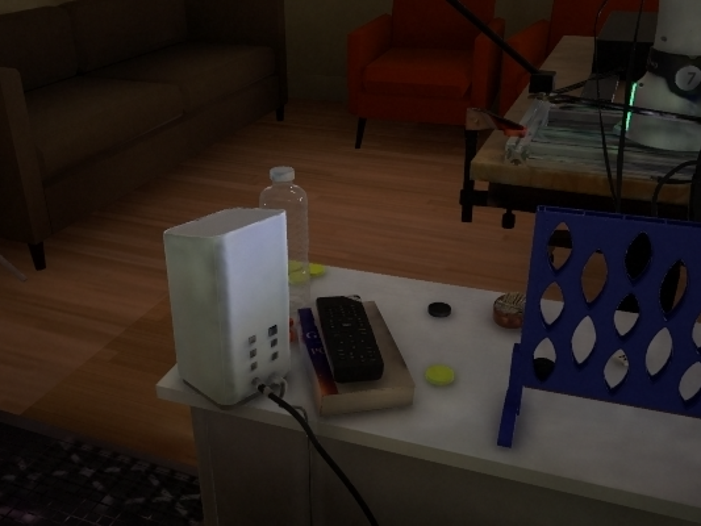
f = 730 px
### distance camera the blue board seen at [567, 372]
75.0 centimetres.

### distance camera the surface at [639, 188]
115.9 centimetres.

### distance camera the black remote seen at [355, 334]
85.5 centimetres.

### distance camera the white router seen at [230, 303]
75.0 centimetres.

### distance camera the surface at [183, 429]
172.8 centimetres.

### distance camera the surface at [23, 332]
211.0 centimetres.

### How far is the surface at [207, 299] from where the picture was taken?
74.9 centimetres.

